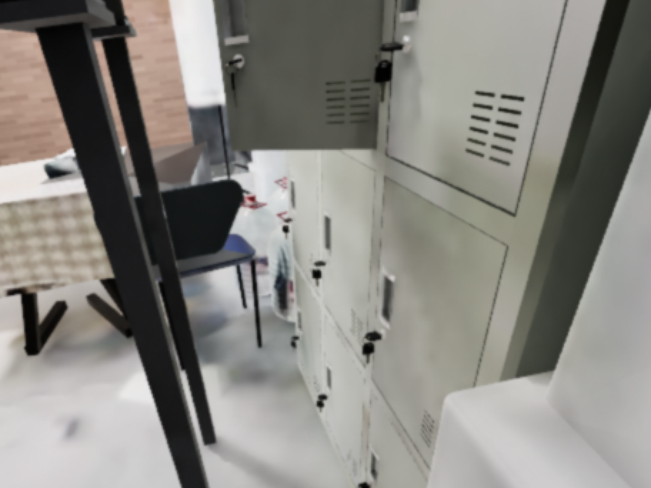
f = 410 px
Operator: The grey locker at (351, 201) — depth?
Robot: 32.2 inches
Operator: Is the point at (351, 216) or the chair at (209, 213) the nearer one?
Robot: The point at (351, 216)
Operator: what is distance between the grey locker at (351, 201) and the chair at (209, 213)
Robot: 22.8 inches
Operator: How far away does the point at (453, 66) sit from the point where this was shot?
Robot: 19.5 inches
Operator: depth from camera for the point at (426, 248)
Robot: 23.4 inches
Operator: What's the camera depth reading for the point at (400, 307)?
Robot: 27.2 inches
Operator: How far does the camera sit from the point at (317, 323)?
Robot: 47.5 inches
Operator: Work out which of the point at (356, 22) and the point at (351, 475) is closer to the camera.
Robot: The point at (356, 22)
